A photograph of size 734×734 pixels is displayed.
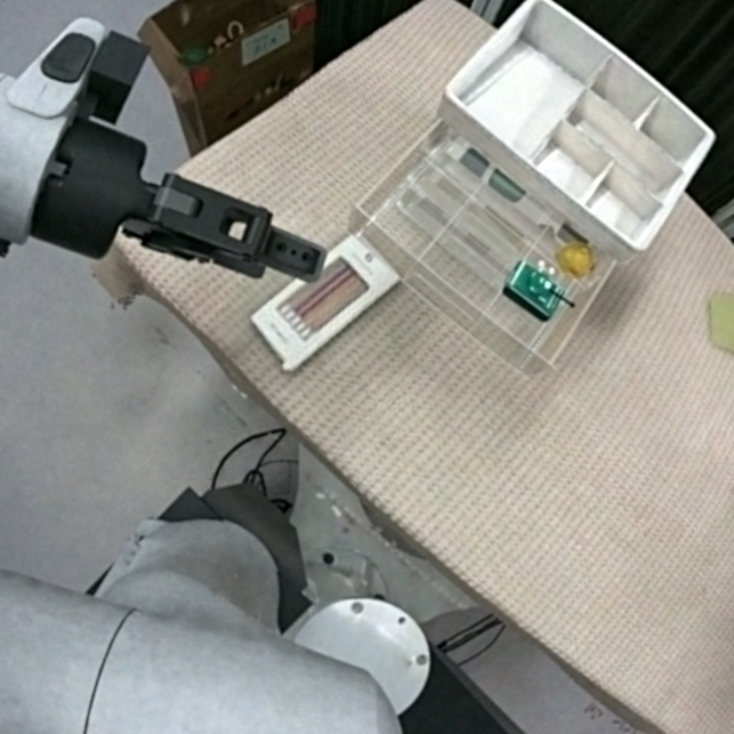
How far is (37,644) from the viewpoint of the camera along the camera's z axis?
17.8 cm

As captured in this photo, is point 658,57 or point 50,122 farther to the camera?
point 658,57

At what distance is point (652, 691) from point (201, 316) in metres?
0.69

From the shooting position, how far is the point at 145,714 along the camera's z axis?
0.566 ft

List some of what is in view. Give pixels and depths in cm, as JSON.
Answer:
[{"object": "green toy tank", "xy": [535, 299], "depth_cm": 47.8}, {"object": "white drawer organizer", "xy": [507, 206], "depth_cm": 51.6}]

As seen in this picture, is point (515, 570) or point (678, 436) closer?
point (515, 570)

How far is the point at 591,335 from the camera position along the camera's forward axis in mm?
644

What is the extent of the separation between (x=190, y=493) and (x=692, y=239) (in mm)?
708

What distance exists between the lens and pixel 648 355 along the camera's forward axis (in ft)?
2.13

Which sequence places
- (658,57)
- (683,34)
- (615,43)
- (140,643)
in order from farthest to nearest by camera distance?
(615,43) > (658,57) > (683,34) > (140,643)

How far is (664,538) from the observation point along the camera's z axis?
0.61m

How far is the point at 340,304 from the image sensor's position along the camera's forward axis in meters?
0.60

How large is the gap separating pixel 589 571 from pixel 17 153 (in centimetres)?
64.9

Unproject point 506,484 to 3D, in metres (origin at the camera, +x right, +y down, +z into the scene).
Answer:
(0.149, 0.126, 0.597)

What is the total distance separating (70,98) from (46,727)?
28.7cm

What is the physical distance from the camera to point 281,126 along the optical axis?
2.096ft

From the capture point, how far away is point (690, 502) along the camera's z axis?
624 millimetres

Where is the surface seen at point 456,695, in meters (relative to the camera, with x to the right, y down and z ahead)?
(0.147, 0.538, 0.833)
